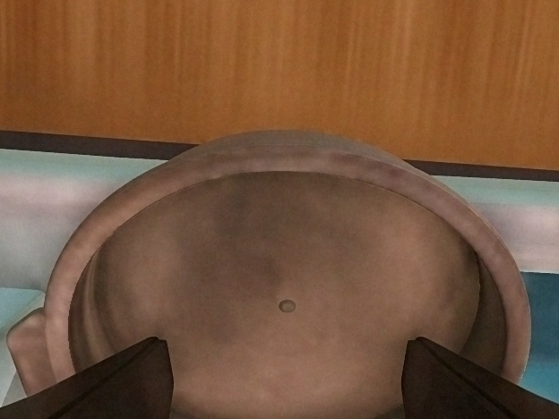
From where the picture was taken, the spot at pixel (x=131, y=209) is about 3.3 inches away.
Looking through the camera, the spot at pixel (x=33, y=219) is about 4.2 inches away.
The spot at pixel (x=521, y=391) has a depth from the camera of 2.8 inches.
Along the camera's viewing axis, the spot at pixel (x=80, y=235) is 3.4 inches out.
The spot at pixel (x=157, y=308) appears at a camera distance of 4.2 inches.
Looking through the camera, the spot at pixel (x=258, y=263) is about 4.0 inches away.
